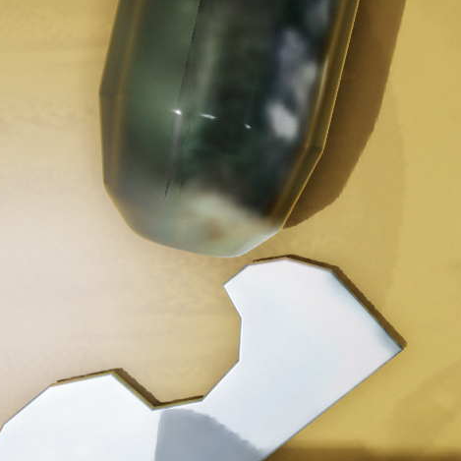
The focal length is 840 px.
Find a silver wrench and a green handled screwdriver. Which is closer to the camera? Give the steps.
Silver wrench: at (96, 431), depth: about 14.8 cm
Green handled screwdriver: at (268, 52), depth: about 10.8 cm
Comparison: 10.8 < 14.8
Closer to the camera: green handled screwdriver
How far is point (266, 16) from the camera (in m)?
0.106
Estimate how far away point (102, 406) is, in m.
0.147
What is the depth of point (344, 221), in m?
0.143
